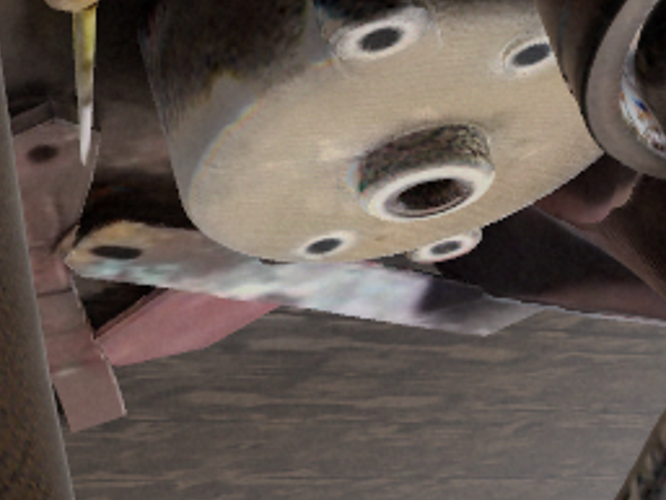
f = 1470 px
Quick one: point (117, 260) nearer the lens than point (563, 29)? Reply YES or NO. NO
I want to know how far the silvery metal bracket near (304, 281) is from the camera. Answer in inches. A rough figure will do. Say it as you would aloud. Thirteen inches
Tell me the distance from the viewpoint to point (364, 190). Answer in inches. A rough figure will do. Say it as you would aloud. Ten inches
What's the camera's distance to point (366, 205), in inches? A rough figure will do. Say it as you would aloud. Ten inches
Point (592, 283) farther than point (260, 182) by, in inches? A rough figure will do. Say it as you would aloud. Four inches
